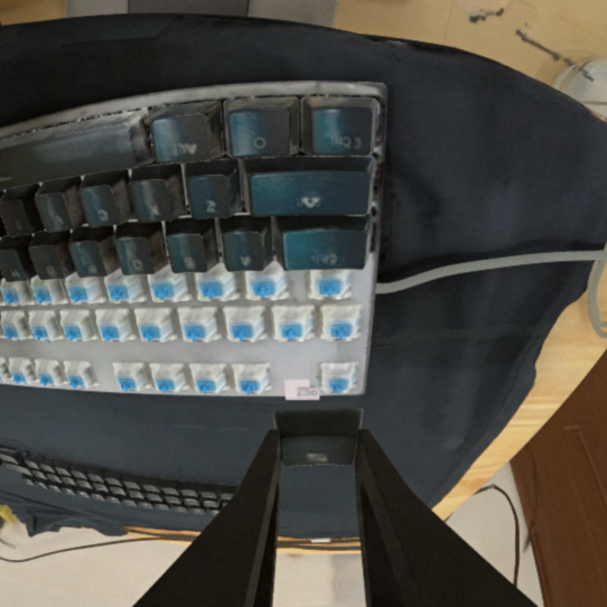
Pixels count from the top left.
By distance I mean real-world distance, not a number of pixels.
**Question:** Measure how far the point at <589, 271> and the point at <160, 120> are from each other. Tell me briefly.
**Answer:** About 20.0 cm.

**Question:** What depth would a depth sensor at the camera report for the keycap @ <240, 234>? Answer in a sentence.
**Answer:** Its depth is about 12.5 cm.

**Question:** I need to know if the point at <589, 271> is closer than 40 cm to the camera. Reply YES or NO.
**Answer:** YES.

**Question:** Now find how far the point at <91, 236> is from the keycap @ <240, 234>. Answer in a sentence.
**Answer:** That's roughly 5.4 cm.

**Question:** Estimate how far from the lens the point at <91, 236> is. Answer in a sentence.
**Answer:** It's about 12.5 cm away.

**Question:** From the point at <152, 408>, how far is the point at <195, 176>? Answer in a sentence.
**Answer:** It's about 17.9 cm.

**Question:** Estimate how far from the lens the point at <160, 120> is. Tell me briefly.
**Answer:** Approximately 10.4 cm.

